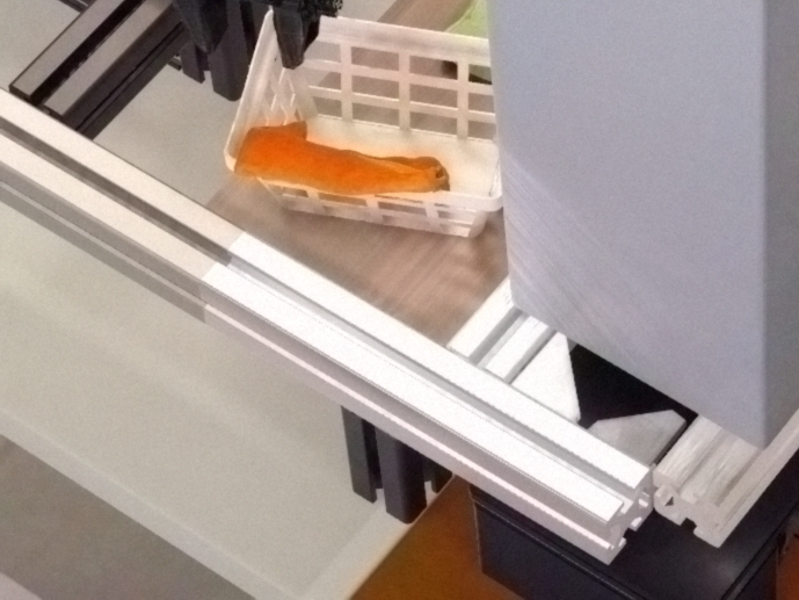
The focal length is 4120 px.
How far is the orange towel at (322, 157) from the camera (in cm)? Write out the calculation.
Physical span ~ 10.6 cm
Opposite edges: (242, 142), (448, 182)
Span in pixels = sqrt((448 - 242)**2 + (182 - 142)**2) = 210 px
Depth = focal length * physical span / span in pixels = 4120 * 10.6 / 210 = 208.0 cm
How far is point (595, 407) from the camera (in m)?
2.068
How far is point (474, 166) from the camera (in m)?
2.153
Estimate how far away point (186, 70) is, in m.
2.300
